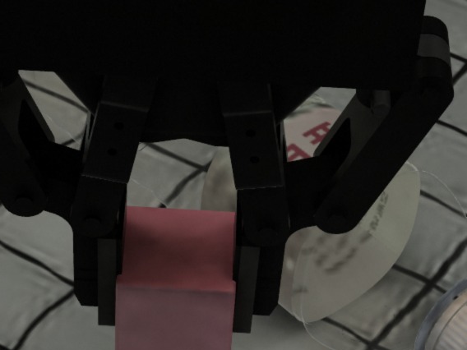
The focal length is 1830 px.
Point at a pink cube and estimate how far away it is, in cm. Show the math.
Pixel: (191, 269)
Opposite edges: (116, 283), (235, 290)
Span in pixels = sqrt((235 - 116)^2 + (290 - 283)^2) = 119 px
Physical span: about 3.3 cm
Distance from the camera = focal length * physical span / span in pixels = 1830 * 3.3 / 119 = 50.7 cm
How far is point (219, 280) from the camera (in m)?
0.50
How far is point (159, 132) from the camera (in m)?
0.47
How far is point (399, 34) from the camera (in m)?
0.36
